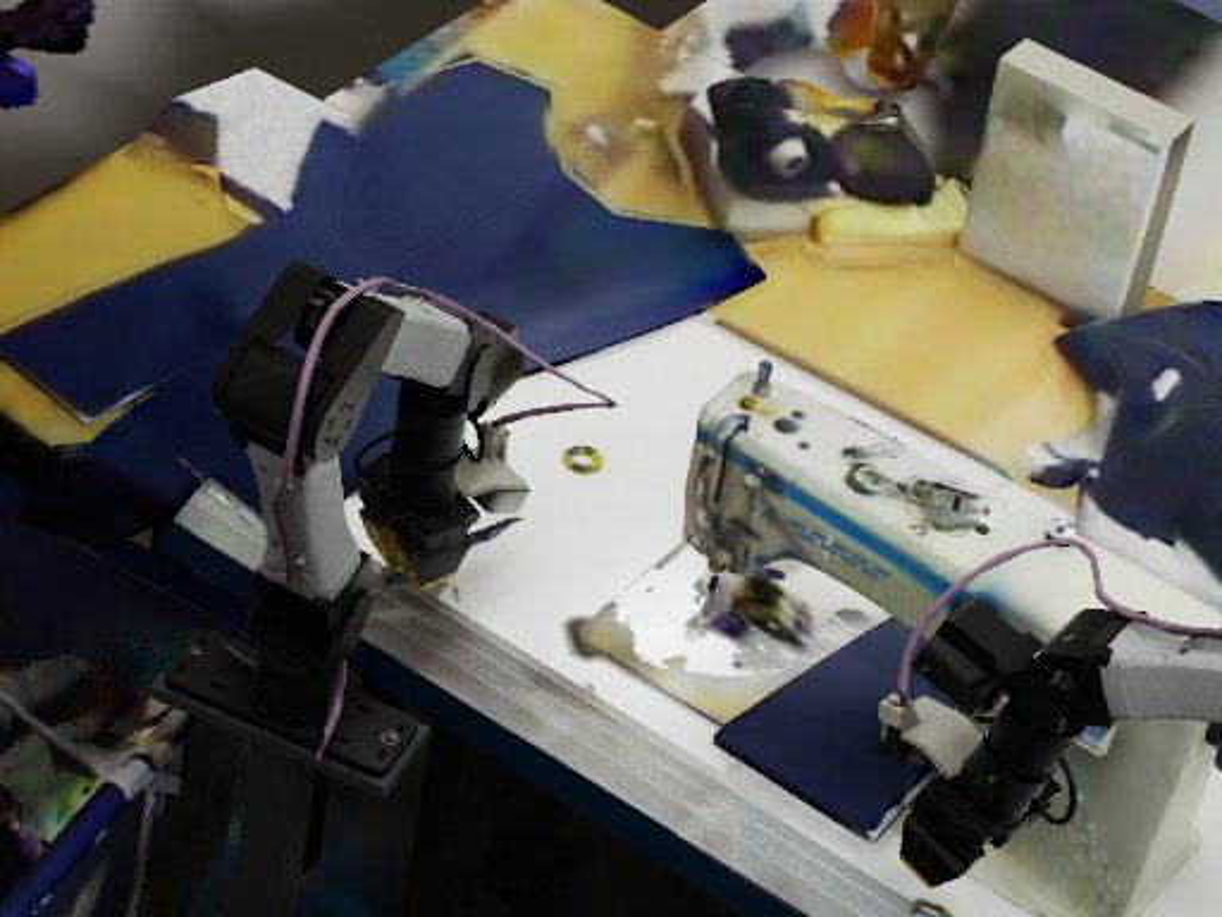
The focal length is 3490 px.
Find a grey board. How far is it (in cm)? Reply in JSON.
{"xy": [1096, 216], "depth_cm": 326.0}
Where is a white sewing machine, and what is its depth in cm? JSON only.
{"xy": [748, 517], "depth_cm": 278.9}
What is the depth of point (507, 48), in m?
3.558
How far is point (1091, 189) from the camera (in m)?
3.251
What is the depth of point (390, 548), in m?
2.880
